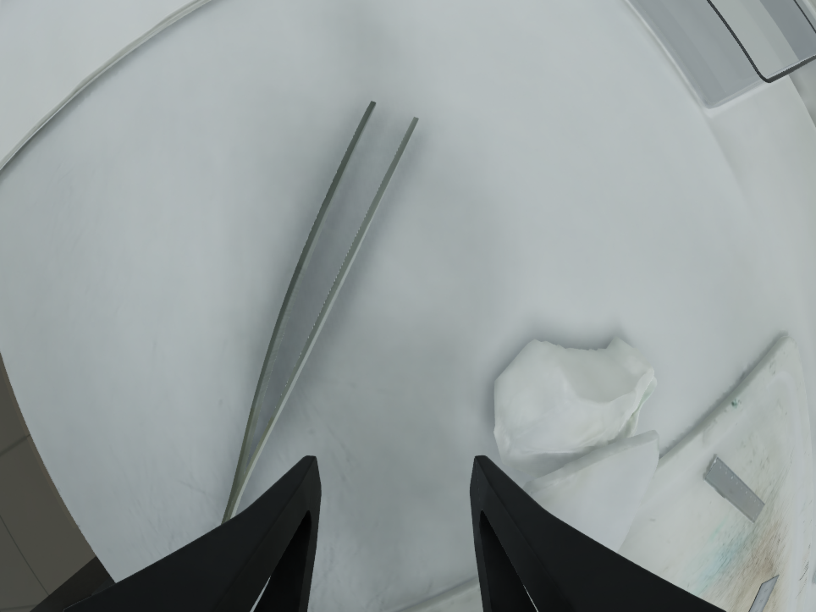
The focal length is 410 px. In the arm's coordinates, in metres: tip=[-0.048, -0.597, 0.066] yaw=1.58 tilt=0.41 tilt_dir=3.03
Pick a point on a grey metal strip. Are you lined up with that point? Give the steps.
Grey metal strip: pixel (724, 482)
Where the gripper would land: (388, 424)
Offset right in the picture: about 0.181 m
Offset up in the picture: about -0.052 m
Picture right, in the arm's axes = (cos(yaw), sin(yaw)) = (cos(1.58), sin(1.58)) = (-0.009, 1.000)
Picture up, in the arm's axes = (-sin(yaw), cos(yaw)) = (-1.000, -0.009)
Move = offset right * picture right + offset up * picture up = 0.181 * (-0.009, 1.000) + (-0.052) * (-1.000, -0.009) = (0.050, 0.181) m
Goal = tip + move = (-0.048, -0.597) + (0.050, 0.181) = (0.002, -0.416) m
Length of the move = sqrt(0.050^2 + 0.181^2) = 0.188 m
Lined up (within 0.02 m)? 0.188 >= 0.02, so no
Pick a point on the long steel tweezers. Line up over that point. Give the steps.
Long steel tweezers: pixel (294, 287)
Where the gripper would land: (388, 424)
Offset right in the picture: about -0.035 m
Offset up in the picture: about 0.053 m
Picture right, in the arm's axes = (cos(yaw), sin(yaw)) = (cos(1.58), sin(1.58)) = (-0.009, 1.000)
Picture up, in the arm's axes = (-sin(yaw), cos(yaw)) = (-1.000, -0.009)
Move = offset right * picture right + offset up * picture up = -0.035 * (-0.009, 1.000) + 0.053 * (-1.000, -0.009) = (-0.053, -0.035) m
Goal = tip + move = (-0.048, -0.597) + (-0.053, -0.035) = (-0.101, -0.632) m
Length of the move = sqrt((-0.053)^2 + (-0.035)^2) = 0.064 m
Lined up already (within 0.02 m)? 0.064 >= 0.02, so no
